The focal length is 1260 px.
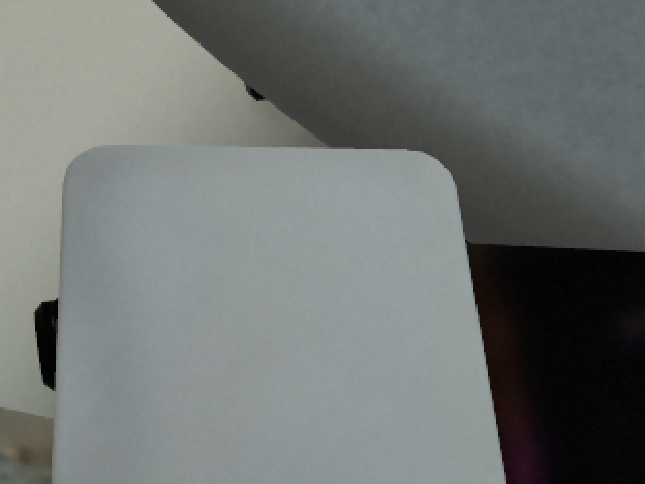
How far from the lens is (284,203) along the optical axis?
20.8 cm

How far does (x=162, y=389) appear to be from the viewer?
187 millimetres

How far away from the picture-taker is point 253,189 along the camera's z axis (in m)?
0.209

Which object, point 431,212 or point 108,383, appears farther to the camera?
point 431,212

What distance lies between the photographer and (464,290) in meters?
0.201

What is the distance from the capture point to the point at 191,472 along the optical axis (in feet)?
0.589

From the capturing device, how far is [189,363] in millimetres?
190

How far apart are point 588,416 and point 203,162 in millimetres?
75

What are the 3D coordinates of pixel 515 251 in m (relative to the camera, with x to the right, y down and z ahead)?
(0.033, 0.002, 0.217)

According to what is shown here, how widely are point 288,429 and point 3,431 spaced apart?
10.33 inches

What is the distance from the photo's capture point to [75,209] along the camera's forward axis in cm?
20.4

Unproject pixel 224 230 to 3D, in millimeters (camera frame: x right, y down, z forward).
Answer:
(-16, -2, 204)

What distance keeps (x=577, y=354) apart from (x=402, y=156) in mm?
45

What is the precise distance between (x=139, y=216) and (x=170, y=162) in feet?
0.040

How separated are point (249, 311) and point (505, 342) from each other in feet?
0.141

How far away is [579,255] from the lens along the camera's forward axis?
217 millimetres

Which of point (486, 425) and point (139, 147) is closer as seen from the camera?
point (486, 425)

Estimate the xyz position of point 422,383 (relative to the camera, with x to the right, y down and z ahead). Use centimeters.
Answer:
(1.5, 2.1, 19.1)

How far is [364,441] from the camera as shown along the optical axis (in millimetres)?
185

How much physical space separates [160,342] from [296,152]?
0.043m
